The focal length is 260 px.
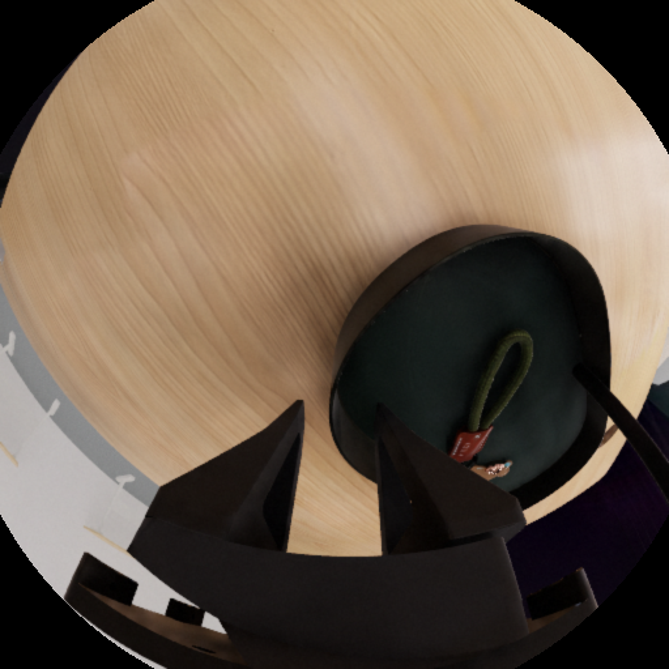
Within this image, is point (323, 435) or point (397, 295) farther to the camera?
point (323, 435)

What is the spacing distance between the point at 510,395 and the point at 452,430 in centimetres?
4.5

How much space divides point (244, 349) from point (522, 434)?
207 millimetres

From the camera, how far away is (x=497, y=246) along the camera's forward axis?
96mm

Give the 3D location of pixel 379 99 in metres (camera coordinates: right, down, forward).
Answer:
(0.018, -0.092, 0.072)

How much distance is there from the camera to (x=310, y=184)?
0.090 m

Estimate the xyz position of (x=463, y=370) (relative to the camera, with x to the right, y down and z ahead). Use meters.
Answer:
(0.069, 0.019, 0.128)

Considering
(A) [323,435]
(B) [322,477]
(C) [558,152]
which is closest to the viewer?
(C) [558,152]

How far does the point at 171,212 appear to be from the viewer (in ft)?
0.306

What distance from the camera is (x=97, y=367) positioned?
137 mm

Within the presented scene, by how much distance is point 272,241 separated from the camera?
0.332 feet

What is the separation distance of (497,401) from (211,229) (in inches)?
6.84

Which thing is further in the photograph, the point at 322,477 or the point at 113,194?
the point at 322,477

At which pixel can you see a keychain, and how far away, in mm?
(473,443), 141 mm

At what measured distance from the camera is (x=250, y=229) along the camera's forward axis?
0.099 metres

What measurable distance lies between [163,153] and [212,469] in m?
0.125

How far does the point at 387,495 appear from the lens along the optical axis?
0.084m

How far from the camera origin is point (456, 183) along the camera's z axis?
0.088m
